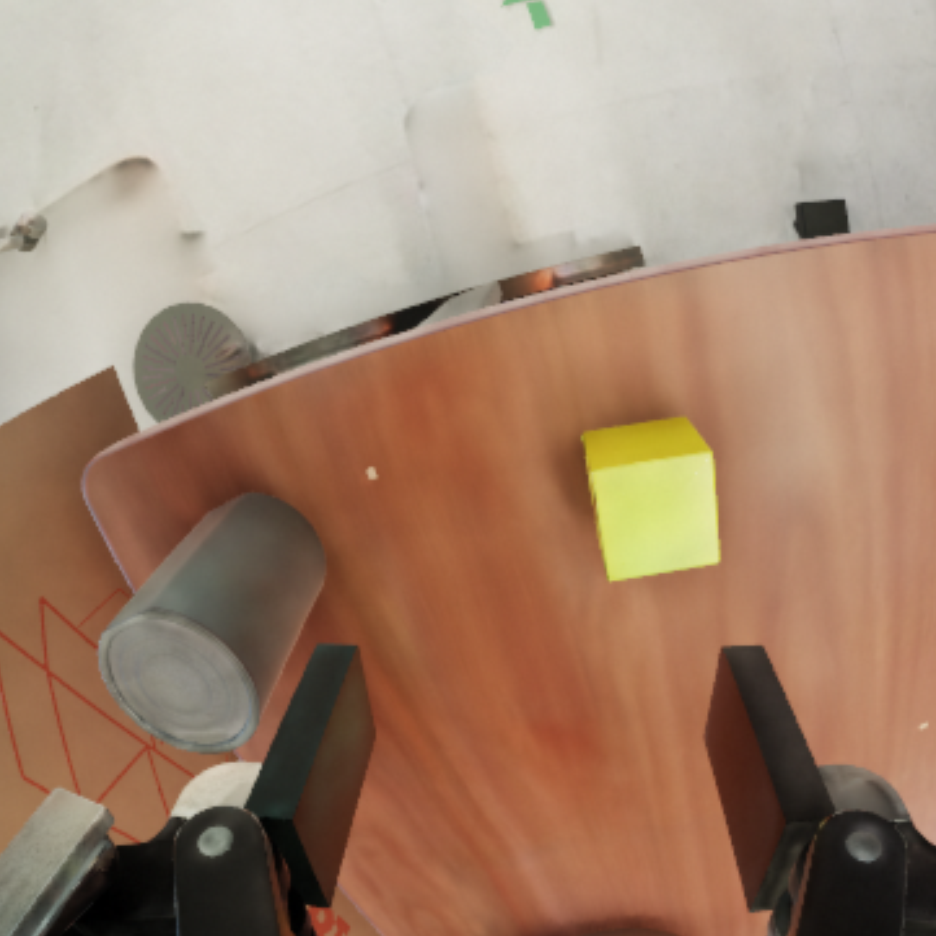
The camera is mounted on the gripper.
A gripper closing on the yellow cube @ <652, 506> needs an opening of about 2.9cm.
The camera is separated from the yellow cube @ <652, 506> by 15.3cm.
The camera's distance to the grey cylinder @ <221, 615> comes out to 13.2cm.
